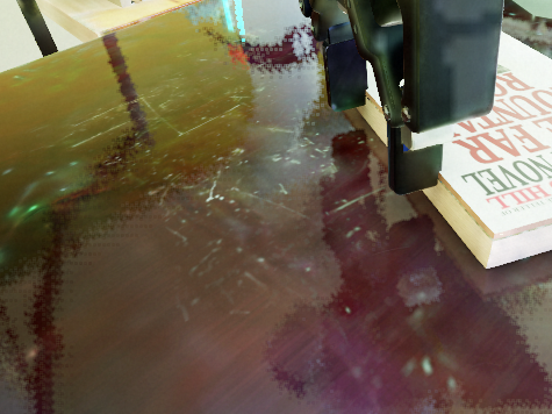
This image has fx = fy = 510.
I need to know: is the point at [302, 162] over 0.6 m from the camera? No
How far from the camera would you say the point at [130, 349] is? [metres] 0.183
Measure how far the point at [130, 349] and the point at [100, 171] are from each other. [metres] 0.127
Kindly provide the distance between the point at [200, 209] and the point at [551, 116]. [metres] 0.169
